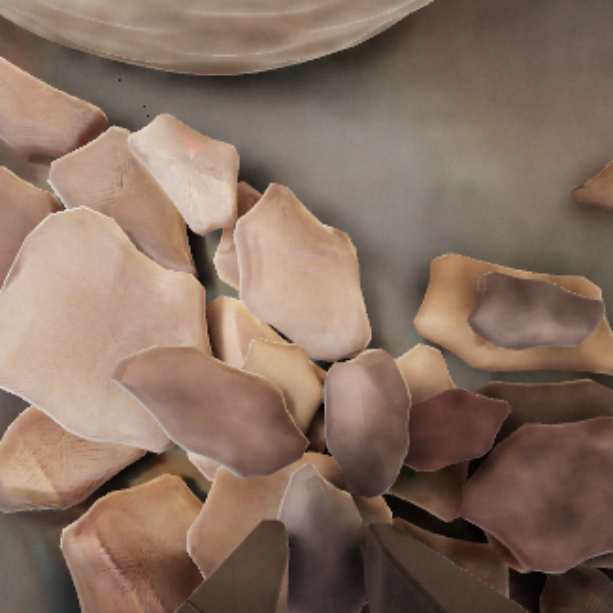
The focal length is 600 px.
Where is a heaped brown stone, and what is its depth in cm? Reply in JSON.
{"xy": [323, 317], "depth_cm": 12.5}
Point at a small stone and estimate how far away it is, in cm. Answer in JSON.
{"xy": [321, 559], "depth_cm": 9.9}
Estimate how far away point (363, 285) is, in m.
0.157
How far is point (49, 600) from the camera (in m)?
0.137
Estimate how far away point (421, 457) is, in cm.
13.0
